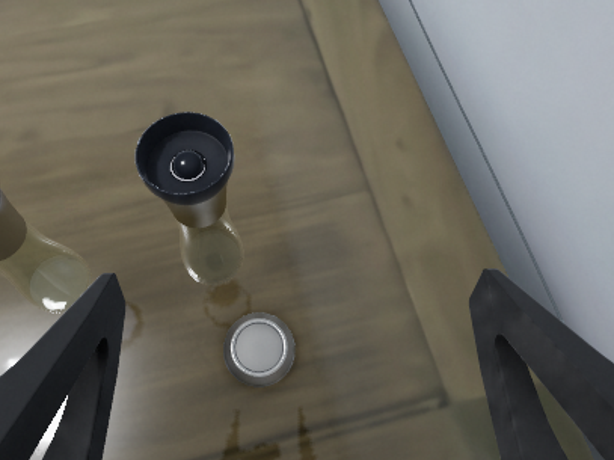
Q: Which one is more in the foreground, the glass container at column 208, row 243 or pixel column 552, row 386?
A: pixel column 552, row 386
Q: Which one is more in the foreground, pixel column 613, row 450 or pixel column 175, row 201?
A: pixel column 613, row 450
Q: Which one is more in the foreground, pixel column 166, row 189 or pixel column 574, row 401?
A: pixel column 574, row 401
